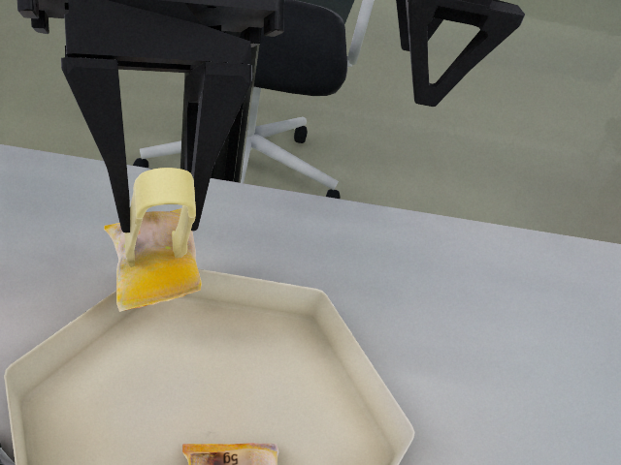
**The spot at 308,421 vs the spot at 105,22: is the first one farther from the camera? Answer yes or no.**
yes

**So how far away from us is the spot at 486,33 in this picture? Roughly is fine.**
~34 centimeters

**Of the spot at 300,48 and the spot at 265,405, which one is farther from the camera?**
the spot at 300,48

